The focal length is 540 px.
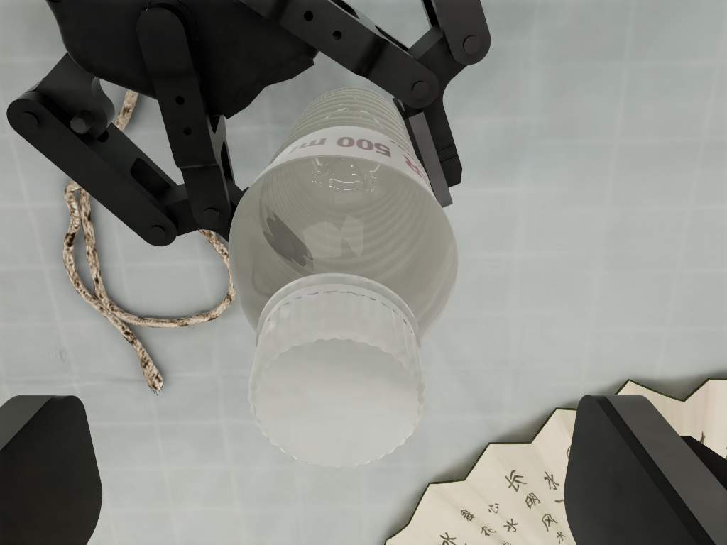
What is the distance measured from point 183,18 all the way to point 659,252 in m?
0.287

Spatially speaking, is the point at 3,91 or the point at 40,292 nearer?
the point at 3,91

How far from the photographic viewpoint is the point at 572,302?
33.0 cm

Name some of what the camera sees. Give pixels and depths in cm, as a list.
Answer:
- curled beige rope (113,316): 33.1 cm

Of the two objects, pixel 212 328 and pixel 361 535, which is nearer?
pixel 212 328

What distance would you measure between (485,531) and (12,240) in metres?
0.365

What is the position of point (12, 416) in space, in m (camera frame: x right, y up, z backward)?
(-0.042, -0.017, -0.065)

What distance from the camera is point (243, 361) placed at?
348mm

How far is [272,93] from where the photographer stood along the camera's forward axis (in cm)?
28.8

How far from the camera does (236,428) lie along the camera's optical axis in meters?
0.367

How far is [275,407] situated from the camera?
3.48 inches

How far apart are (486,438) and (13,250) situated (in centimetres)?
31.9

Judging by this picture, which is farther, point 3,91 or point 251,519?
point 251,519

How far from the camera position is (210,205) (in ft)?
0.583

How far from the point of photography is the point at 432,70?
0.547 feet

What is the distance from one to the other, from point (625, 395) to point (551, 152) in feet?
0.828

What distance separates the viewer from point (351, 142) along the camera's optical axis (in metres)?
0.147

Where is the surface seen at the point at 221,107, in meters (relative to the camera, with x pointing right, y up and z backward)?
(-0.042, 0.049, -0.162)
